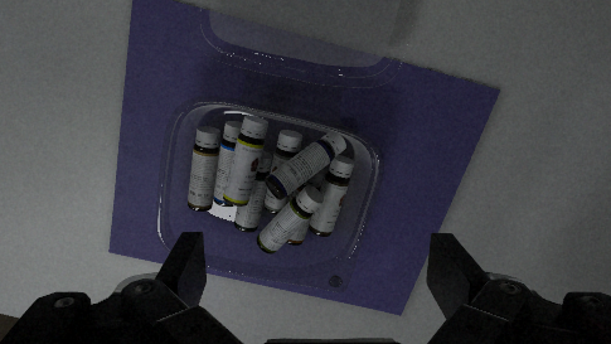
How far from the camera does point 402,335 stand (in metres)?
0.508

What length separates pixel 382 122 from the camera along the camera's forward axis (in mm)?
414

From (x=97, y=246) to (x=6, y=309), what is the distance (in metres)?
0.144

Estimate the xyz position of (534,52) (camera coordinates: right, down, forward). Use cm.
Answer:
(19.9, -10.4, 39.8)

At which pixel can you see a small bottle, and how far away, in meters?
(291, 209), 0.391 meters

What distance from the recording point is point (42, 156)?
0.421 m

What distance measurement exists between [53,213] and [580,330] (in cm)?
46.6

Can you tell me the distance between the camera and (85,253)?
46.1cm

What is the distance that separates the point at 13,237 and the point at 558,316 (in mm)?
503

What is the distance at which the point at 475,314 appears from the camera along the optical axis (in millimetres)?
99

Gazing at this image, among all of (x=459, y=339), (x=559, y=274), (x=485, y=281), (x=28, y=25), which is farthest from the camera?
(x=559, y=274)

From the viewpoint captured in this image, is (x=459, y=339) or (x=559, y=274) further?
(x=559, y=274)

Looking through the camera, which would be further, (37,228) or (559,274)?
(559,274)

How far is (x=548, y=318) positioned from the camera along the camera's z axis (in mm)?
115

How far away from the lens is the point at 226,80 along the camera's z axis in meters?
0.397

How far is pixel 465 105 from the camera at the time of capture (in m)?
0.410

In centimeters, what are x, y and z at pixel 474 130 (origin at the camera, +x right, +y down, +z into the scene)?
(15.6, -3.8, 41.8)

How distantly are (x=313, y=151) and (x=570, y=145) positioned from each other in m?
0.248
